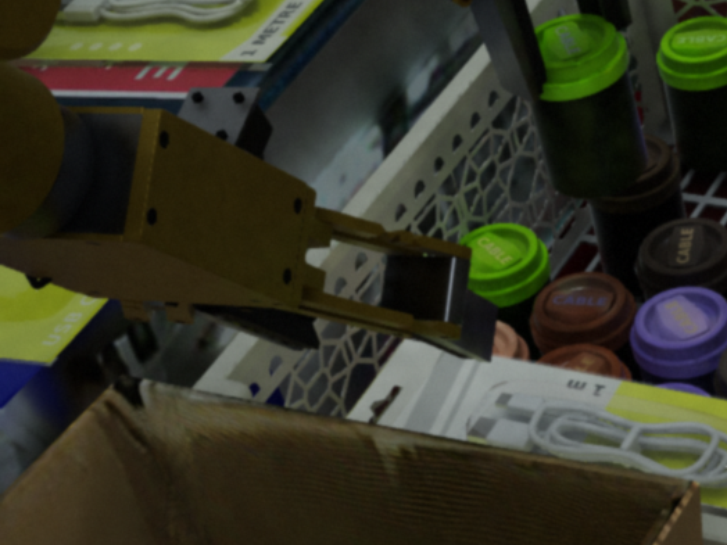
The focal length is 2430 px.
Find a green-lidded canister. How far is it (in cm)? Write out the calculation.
Pixel: (579, 64)
Edges: (566, 15), (601, 196)
Size in pixels = √((601 - 566)² + (196 - 15)²) = 184 px
Actual size ≈ 8.5 cm
Depth = focal length × actual size / size in pixels = 2430 × 8.5 / 184 = 112.3 cm
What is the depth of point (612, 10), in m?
1.102
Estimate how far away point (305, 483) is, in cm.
99.3
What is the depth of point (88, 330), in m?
1.040
